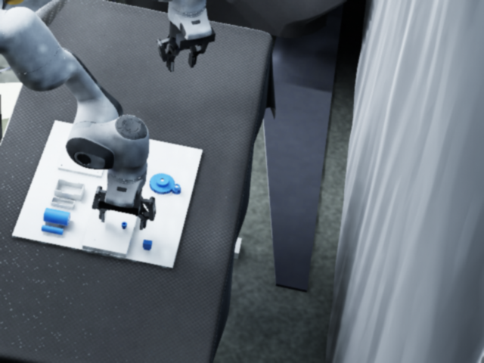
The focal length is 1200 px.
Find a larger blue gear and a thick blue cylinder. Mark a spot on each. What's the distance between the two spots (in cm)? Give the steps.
Larger blue gear: pixel (169, 181), depth ≈ 295.7 cm
Thick blue cylinder: pixel (49, 218), depth ≈ 282.0 cm
Difference in the image plane ≈ 28.8 cm
Depth difference = 295.7 - 282.0 = 13.7 cm
Straight-line distance = √(difference in the image plane² + depth difference²) = √(28.8² + 13.7²) = 31.9 cm
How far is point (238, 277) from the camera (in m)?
3.801
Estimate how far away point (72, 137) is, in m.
2.599
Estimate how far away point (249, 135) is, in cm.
310.8
